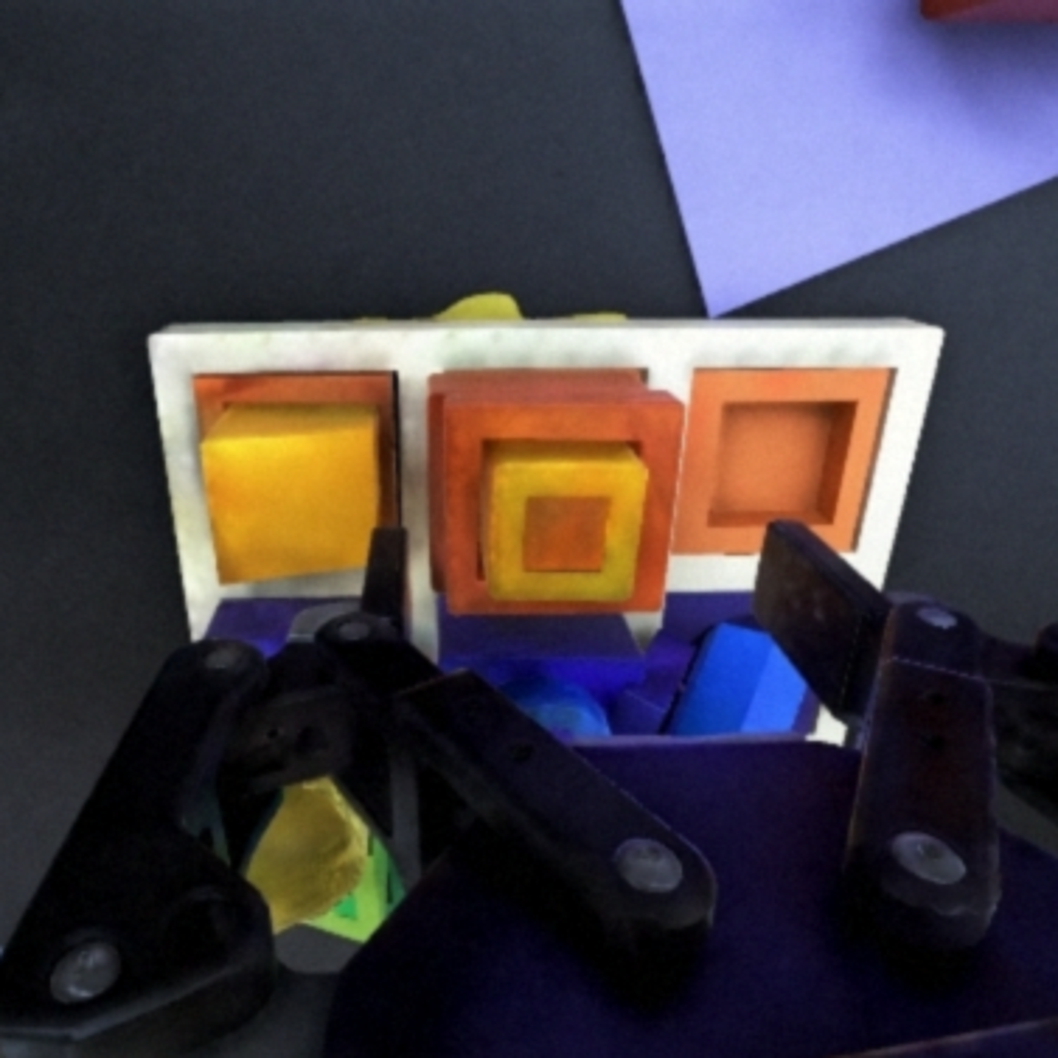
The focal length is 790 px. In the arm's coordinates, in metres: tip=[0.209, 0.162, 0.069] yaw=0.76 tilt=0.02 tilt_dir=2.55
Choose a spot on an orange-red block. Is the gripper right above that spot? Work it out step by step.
Orange-red block: at (447, 383)
Spot straight below the gripper: (566, 525)
Offset right in the image: about -0.026 m
Offset up in the image: about 0.026 m
Image right, in the arm's axes = (cos(yaw), sin(yaw)) = (cos(0.76), sin(0.76)) = (0.725, 0.689)
Image up, in the arm's axes = (-sin(yaw), cos(yaw)) = (-0.689, 0.725)
Move = offset right * image right + offset up * image up = -0.026 * (0.725, 0.689) + 0.026 * (-0.689, 0.725) = (-0.037, 0.001) m
Goal = tip + move = (0.209, 0.162) + (-0.037, 0.001) = (0.172, 0.163) m
Length of the move = sqrt((-0.037)^2 + 0.001^2) = 0.037 m
Lined up (within 0.02 m)? 0.037 >= 0.02, so no
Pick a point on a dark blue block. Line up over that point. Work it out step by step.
Dark blue block: at (632, 714)
Spot straight below the gripper: (566, 525)
Offset right in the image: about 0.021 m
Offset up in the image: about -0.055 m
Image right, in the arm's axes = (cos(yaw), sin(yaw)) = (cos(0.76), sin(0.76)) = (0.725, 0.689)
Image up, in the arm's axes = (-sin(yaw), cos(yaw)) = (-0.689, 0.725)
Move = offset right * image right + offset up * image up = 0.021 * (0.725, 0.689) + (-0.055) * (-0.689, 0.725) = (0.053, -0.025) m
Goal = tip + move = (0.209, 0.162) + (0.053, -0.025) = (0.262, 0.137) m
Length of the move = sqrt(0.053^2 + (-0.025)^2) = 0.059 m
Lined up before moving (within 0.02 m)? 0.059 >= 0.02, so no
